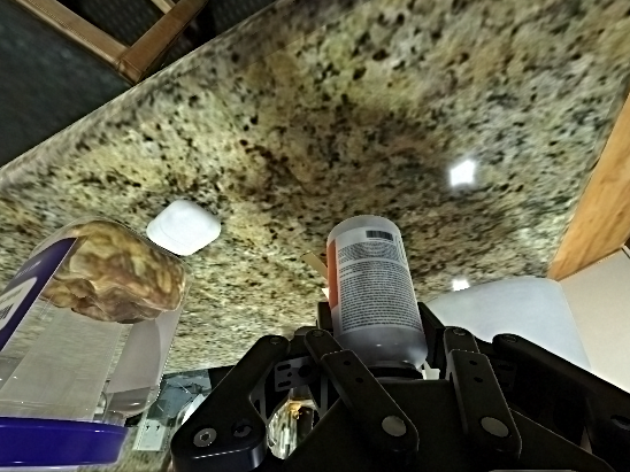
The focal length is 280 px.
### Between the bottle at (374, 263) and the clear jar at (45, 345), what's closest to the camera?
bottle

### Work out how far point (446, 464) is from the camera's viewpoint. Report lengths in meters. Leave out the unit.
0.062

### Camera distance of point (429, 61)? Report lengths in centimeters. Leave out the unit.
15.4

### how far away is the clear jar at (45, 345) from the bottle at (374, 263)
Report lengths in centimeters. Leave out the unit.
21.1

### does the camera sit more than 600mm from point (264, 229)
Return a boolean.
False

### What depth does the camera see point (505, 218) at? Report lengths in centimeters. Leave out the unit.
24.3

